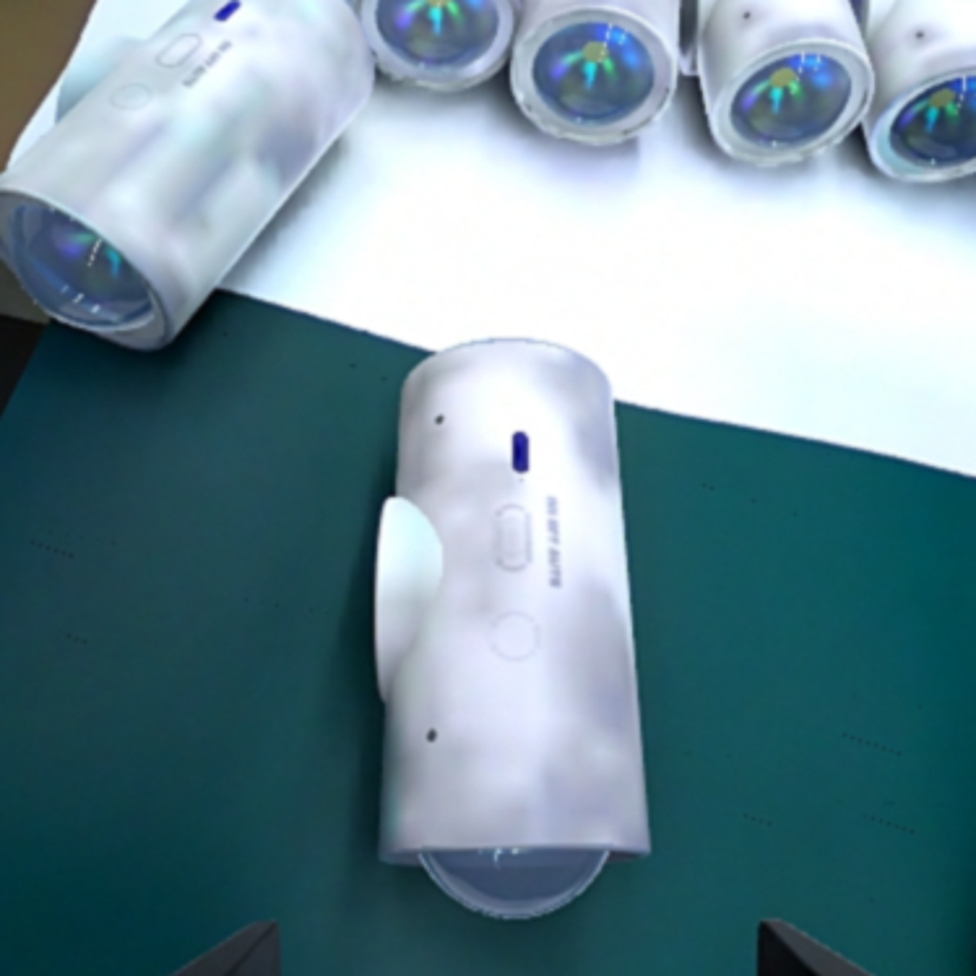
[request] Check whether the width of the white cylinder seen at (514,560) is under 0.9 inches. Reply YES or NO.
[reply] NO
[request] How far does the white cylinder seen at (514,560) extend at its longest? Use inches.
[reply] 4.1 inches
